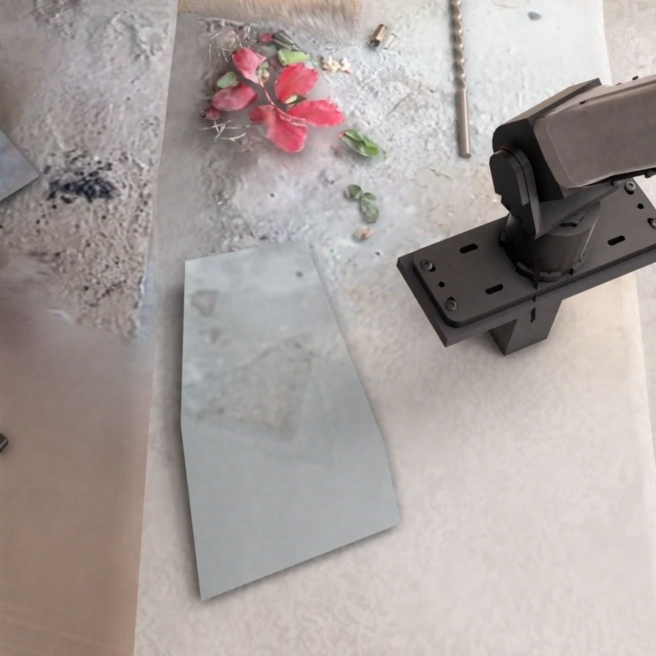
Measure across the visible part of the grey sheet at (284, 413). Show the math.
Real size ≈ 15.1 cm
Opposite edges: (181, 433), (366, 398)
Size in the image = √((366 − 181)² + (433 − 398)²) = 188 px
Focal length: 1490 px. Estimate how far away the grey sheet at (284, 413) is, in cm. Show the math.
Distance from the camera = focal length × real size ÷ size in the image = 1490 × 15.1 ÷ 188 = 119.7 cm
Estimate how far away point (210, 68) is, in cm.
135.4
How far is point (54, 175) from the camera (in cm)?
115.5
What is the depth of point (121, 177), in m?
1.161
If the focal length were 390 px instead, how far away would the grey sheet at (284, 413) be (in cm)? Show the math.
Distance from the camera = focal length × real size ÷ size in the image = 390 × 15.1 ÷ 188 = 31.3 cm
